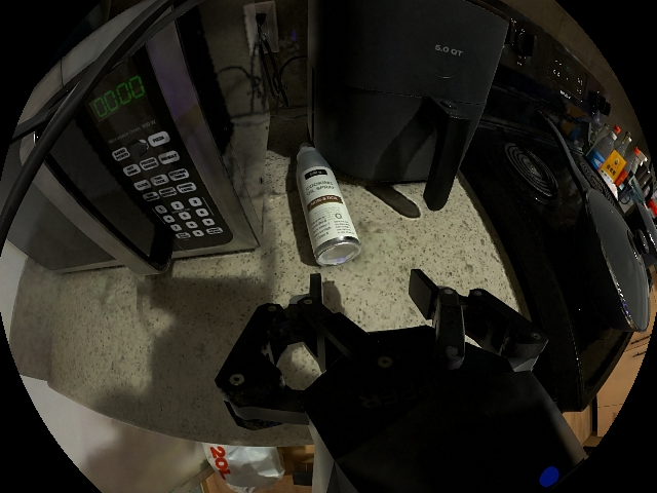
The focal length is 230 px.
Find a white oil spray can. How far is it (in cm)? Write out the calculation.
Location: (322, 206)
Opposite edges: (304, 211), (343, 200)
Size in pixels = sqrt((343 - 304)**2 + (211 - 200)**2) = 41 px
Real size ~ 4.9 cm
Distance from the camera = focal length * real size / size in pixels = 230 * 4.9 / 41 = 27.5 cm
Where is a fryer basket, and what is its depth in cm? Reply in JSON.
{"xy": [352, 117], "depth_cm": 24.3}
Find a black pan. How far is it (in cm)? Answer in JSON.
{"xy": [585, 242], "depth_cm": 18.0}
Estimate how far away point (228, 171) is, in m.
0.161
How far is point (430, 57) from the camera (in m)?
0.164
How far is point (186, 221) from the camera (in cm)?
18.7
